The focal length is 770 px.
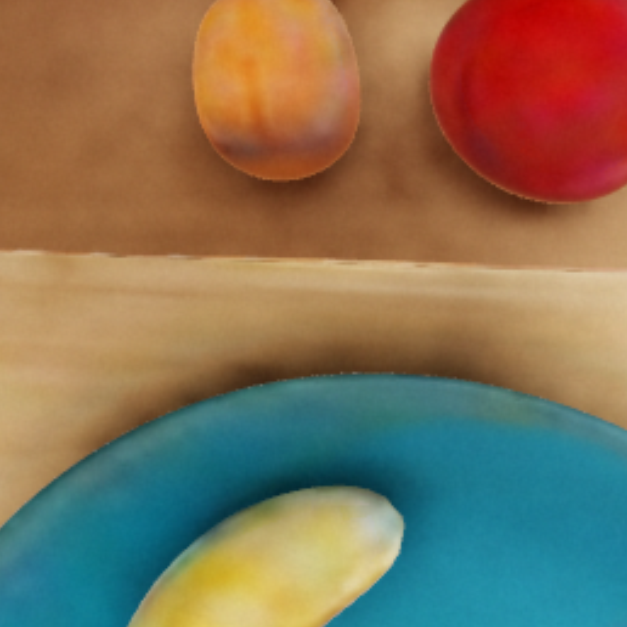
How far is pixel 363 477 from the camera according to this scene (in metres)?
0.196

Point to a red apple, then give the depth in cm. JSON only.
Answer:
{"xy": [591, 113], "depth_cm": 22.3}

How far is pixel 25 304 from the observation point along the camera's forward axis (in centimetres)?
20.7

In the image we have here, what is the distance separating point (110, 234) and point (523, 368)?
7.35 inches

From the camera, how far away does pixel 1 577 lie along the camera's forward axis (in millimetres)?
201

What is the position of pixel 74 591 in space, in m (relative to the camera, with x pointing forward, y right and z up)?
(0.210, -0.058, -0.066)

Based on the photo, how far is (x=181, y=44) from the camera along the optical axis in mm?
294

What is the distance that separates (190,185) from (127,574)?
0.149 m

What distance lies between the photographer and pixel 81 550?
204 mm

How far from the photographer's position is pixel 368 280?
193 millimetres

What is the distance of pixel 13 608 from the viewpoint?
20.7 cm

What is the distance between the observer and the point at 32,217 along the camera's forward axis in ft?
1.041

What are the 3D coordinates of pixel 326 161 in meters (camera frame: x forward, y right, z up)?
(0.270, 0.005, 0.056)

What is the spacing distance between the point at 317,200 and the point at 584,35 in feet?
0.396

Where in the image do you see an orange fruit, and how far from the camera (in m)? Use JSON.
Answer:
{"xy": [246, 81], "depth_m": 0.247}
